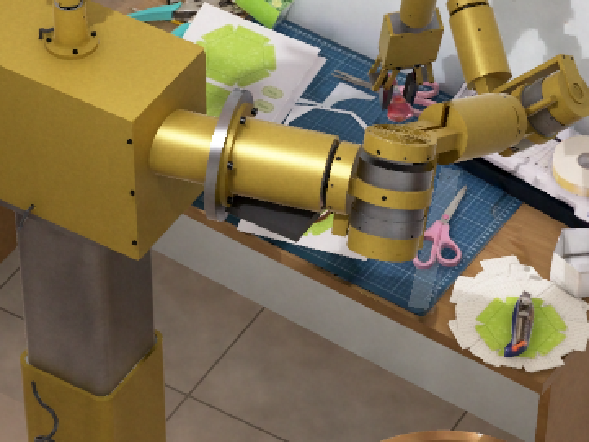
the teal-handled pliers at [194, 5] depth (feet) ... 14.3
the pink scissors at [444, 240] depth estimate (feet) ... 13.1
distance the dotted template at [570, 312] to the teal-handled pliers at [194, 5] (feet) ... 2.9
